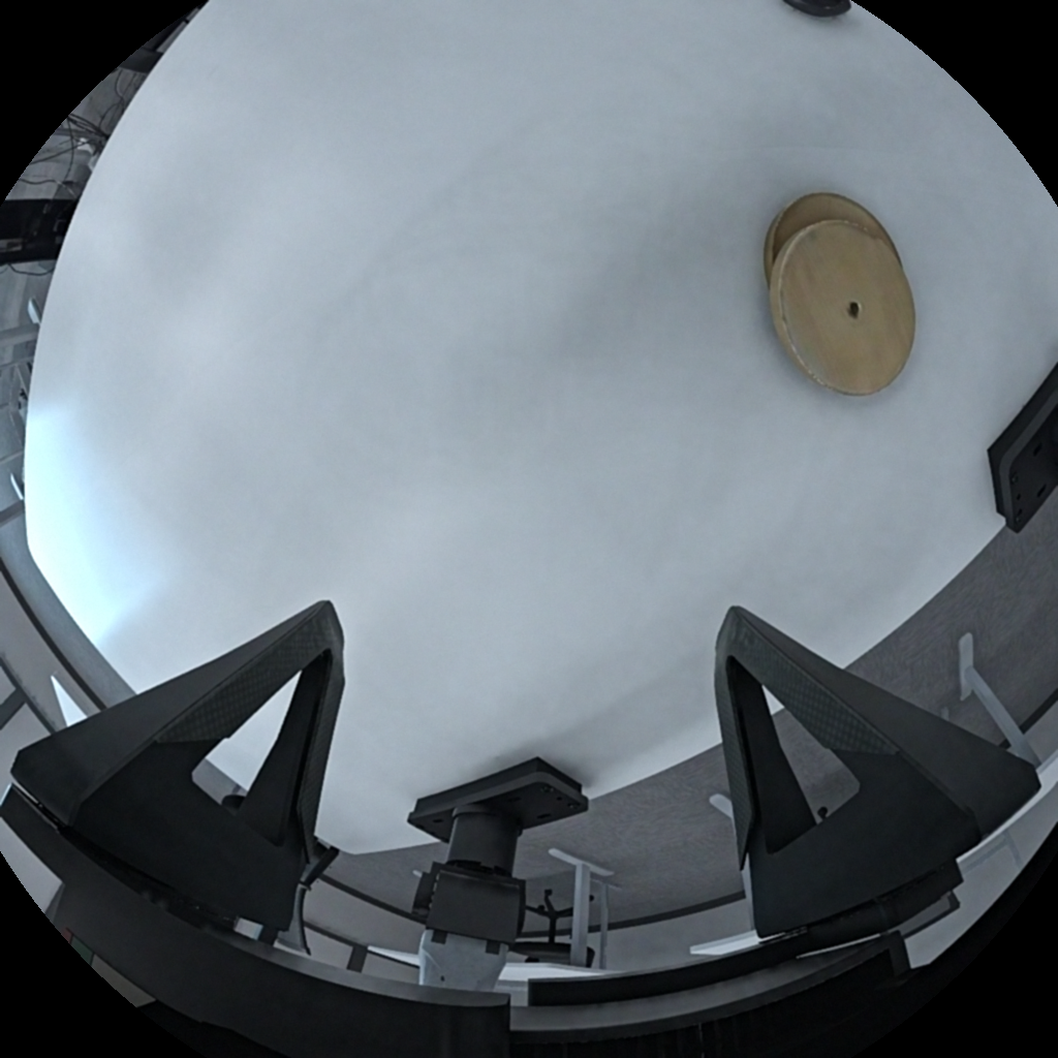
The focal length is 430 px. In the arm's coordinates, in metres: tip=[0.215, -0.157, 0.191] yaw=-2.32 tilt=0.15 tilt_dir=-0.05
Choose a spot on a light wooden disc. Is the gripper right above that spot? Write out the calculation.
Light wooden disc: pixel (861, 299)
Going straight down, the gripper lands at: (555, 461)
Error right in the picture ≈ 0.152 m
Error up in the picture ≈ 0.105 m
Picture right, in the arm's axes = (cos(yaw), sin(yaw)) = (cos(-2.32), sin(-2.32)) = (-0.681, -0.732)
Picture up, in the arm's axes = (-sin(yaw), cos(yaw)) = (0.732, -0.681)
Move = error right × picture right + error up × picture up = 0.152 × (-0.681, -0.732) + 0.105 × (0.732, -0.681) = (-0.027, -0.183) m
New position = tip + move = (0.215, -0.157) + (-0.027, -0.183) = (0.188, -0.340) m
Length of the move = √((-0.027)² + (-0.183)²) = 0.185 m
Lined up (within 0.02 m)? 0.185 ≥ 0.02, so no
